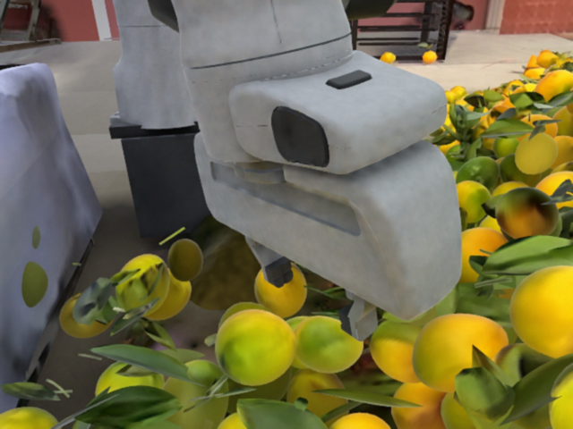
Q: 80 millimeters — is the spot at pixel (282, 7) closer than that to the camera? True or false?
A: false
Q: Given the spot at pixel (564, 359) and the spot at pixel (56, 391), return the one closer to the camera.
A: spot at pixel (564, 359)
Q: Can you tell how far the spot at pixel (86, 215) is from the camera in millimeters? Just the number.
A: 575
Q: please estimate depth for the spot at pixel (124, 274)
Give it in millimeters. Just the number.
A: 386
